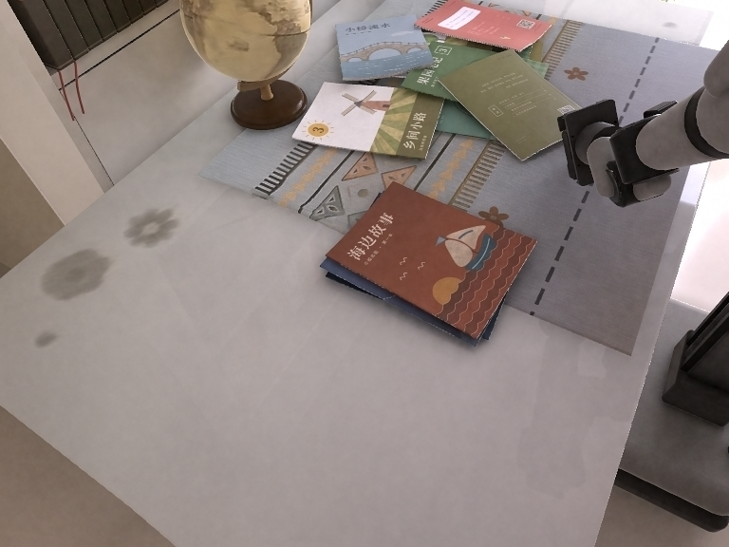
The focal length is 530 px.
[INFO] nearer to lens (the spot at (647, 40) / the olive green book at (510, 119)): the olive green book at (510, 119)
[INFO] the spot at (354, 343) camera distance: 26 in
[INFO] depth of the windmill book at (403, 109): 36 in
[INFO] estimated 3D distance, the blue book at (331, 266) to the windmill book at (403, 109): 14 in
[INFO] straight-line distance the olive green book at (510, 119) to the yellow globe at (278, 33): 15 in
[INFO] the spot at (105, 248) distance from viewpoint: 30 in
